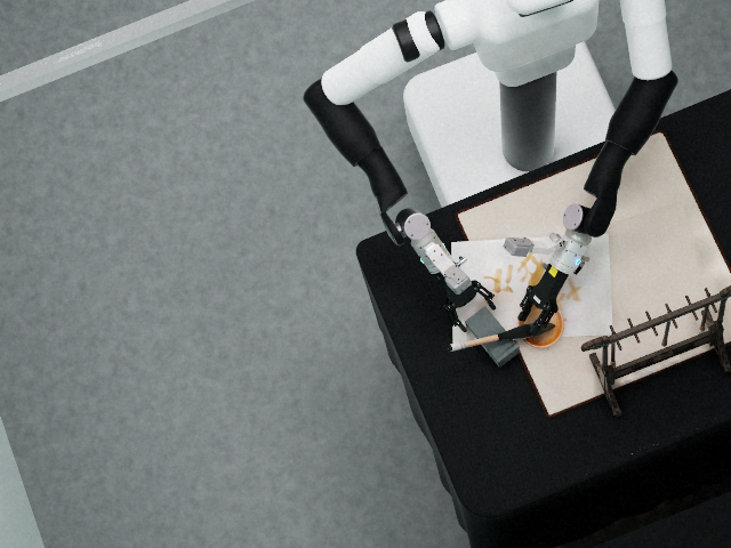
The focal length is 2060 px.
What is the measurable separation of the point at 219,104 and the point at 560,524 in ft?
5.092

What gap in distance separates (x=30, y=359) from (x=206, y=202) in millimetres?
614

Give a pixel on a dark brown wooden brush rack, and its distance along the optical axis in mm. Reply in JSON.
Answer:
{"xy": [715, 331], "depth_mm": 4292}

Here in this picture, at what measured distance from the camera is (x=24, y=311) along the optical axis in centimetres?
538.8

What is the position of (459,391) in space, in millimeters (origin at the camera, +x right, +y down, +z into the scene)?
(203, 252, 4437)

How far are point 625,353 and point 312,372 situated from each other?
1088 mm

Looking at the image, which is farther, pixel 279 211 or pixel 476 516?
pixel 279 211

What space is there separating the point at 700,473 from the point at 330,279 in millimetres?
1119

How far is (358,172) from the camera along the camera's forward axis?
17.736 ft

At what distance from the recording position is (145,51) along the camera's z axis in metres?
5.576

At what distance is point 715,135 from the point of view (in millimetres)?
4551

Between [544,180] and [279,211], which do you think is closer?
[544,180]

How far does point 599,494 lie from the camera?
4544 millimetres

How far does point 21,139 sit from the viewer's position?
5.537 m

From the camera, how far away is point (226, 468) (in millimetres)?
5203

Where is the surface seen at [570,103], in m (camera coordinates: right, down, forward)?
(0.509, -0.424, 5.114)

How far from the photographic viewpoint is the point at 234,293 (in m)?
5.341

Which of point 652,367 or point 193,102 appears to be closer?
point 652,367
